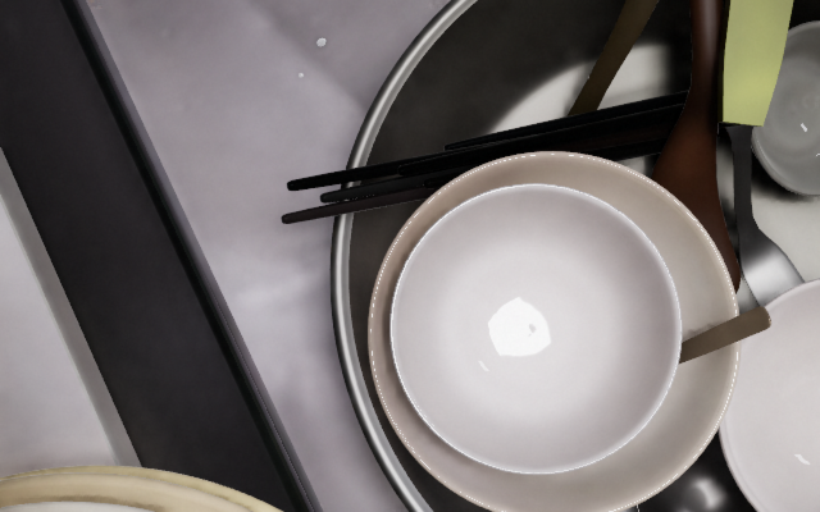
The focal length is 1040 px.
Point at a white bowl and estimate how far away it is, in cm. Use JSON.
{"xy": [545, 274], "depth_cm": 45.2}
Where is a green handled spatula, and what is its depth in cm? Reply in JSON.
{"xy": [743, 95], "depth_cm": 42.5}
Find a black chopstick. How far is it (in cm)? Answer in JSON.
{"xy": [455, 159], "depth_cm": 42.7}
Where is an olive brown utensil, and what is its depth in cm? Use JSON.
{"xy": [628, 21], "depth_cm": 44.1}
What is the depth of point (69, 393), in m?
0.300
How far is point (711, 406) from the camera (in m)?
0.414
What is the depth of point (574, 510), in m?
0.410
